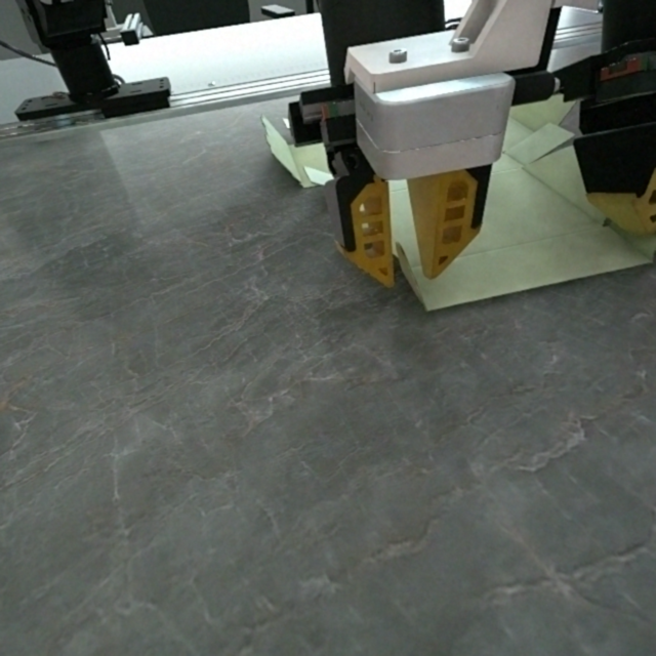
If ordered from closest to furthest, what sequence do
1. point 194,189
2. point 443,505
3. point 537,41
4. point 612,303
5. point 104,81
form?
point 537,41 < point 443,505 < point 612,303 < point 194,189 < point 104,81

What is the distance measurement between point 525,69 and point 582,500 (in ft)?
0.509

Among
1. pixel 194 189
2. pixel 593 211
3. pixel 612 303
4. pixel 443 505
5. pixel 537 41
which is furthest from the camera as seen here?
pixel 194 189

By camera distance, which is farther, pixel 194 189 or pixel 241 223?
pixel 194 189

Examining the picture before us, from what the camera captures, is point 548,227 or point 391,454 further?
point 548,227

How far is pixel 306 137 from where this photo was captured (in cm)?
19.5

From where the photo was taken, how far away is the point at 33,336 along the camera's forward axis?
0.808 feet

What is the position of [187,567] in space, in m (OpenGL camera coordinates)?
(-0.053, -0.090, -0.149)

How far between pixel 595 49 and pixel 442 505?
0.737 meters

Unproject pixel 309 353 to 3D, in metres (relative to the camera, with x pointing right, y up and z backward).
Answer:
(-0.010, -0.014, -0.219)

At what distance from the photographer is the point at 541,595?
0.443ft

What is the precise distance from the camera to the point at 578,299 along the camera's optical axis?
0.231m

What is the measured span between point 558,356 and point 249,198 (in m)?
0.270

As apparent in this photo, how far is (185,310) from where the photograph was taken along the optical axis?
25.3cm

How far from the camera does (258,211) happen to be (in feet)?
1.092

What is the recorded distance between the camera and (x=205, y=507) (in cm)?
16.4

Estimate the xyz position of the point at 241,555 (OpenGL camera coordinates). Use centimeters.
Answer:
(-3.3, -8.6, -15.1)

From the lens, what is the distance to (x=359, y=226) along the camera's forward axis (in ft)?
0.642

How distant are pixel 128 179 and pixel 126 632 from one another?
1.267 feet

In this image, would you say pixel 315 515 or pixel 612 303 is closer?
pixel 315 515

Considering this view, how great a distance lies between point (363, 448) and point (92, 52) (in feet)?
2.004

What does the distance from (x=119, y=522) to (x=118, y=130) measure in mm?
509

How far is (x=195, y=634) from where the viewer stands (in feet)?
0.442
